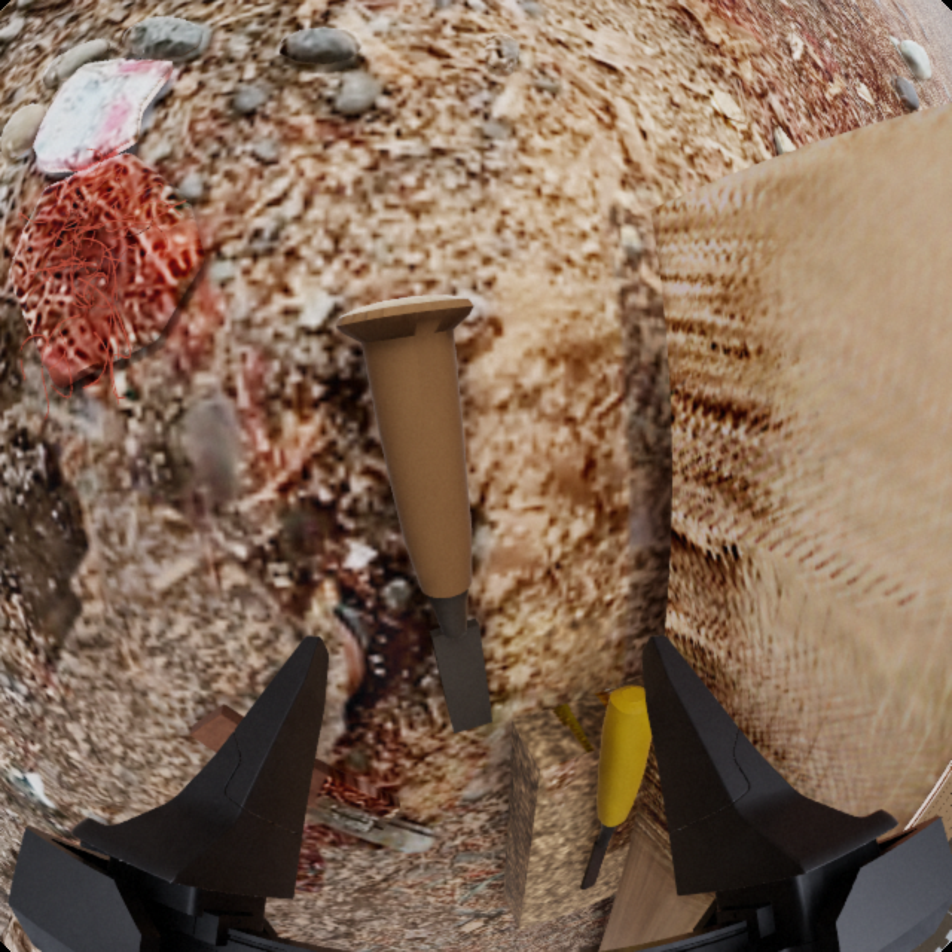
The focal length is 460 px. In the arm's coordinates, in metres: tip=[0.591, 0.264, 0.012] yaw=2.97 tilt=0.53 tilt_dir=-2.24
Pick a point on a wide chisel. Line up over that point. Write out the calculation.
Wide chisel: at (430, 496)
Where the gripper would land: (433, 553)
Offset right in the picture ≈ -0.001 m
Offset up in the picture ≈ 0.025 m
Picture right, in the arm's axes = (cos(yaw), sin(yaw)) = (cos(2.97), sin(2.97)) = (-0.985, 0.171)
Picture up, in the arm's axes = (-sin(yaw), cos(yaw)) = (-0.171, -0.985)
Move = offset right * picture right + offset up * picture up = -0.001 * (-0.985, 0.171) + 0.025 * (-0.171, -0.985) = (-0.003, -0.025) m
New position = tip + move = (0.591, 0.264) + (-0.003, -0.025) = (0.588, 0.239) m
Distance to move = sqrt((-0.003)^2 + (-0.025)^2) = 0.025 m
Lined up already (within 0.02 m)? 0.025 >= 0.02, so no
